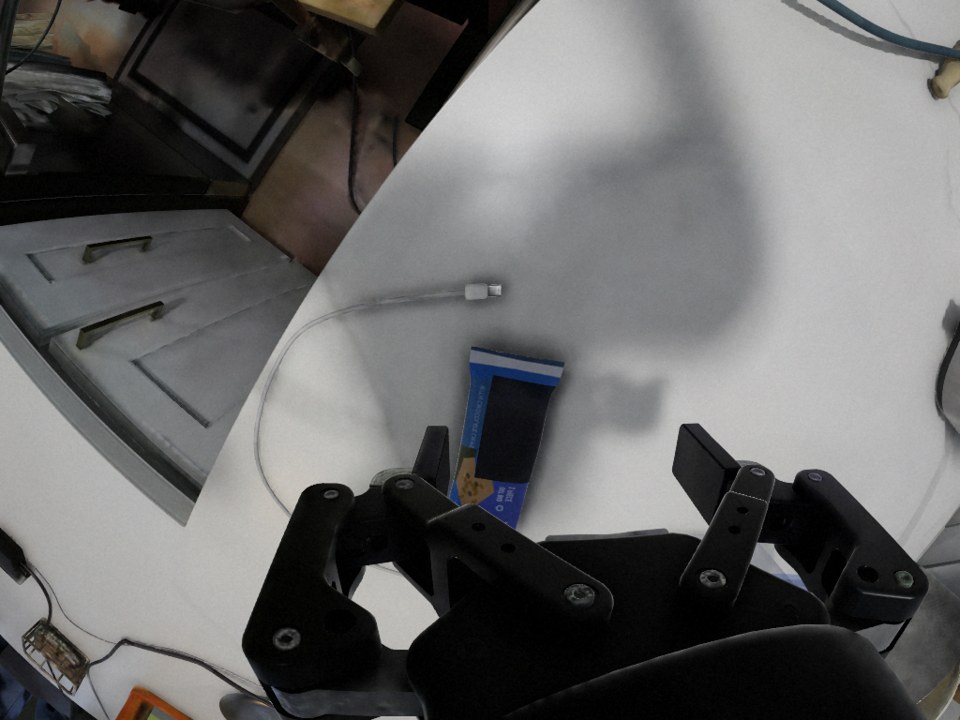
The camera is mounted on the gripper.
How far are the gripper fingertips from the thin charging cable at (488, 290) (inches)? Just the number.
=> 3.7
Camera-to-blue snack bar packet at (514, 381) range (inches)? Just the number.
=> 9.4
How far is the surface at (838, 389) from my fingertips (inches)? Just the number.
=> 9.2
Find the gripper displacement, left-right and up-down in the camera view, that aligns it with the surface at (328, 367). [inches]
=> left 4.7, up 0.0
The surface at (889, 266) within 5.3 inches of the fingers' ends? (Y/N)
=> N.
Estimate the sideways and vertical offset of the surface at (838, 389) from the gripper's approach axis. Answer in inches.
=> right 8.6, down 0.6
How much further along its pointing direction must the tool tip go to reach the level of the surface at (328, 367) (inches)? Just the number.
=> 3.2
